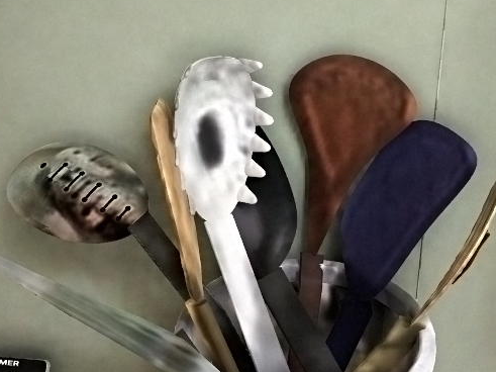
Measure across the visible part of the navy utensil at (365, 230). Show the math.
True size ≈ 4.5 cm
Edges: (343, 216), (407, 257)
Size in pixels = √((407 − 343)² + (257 − 216)²) = 76 px
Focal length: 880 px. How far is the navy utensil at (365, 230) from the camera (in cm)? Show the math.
Depth = focal length × true size / size in pixels = 880 × 4.5 / 76 = 52.1 cm
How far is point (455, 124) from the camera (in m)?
0.496
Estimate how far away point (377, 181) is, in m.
0.507
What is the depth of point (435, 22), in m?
0.472
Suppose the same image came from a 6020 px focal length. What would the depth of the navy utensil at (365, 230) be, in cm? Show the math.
Depth = focal length × true size / size in pixels = 6020 × 4.5 / 76 = 356.4 cm
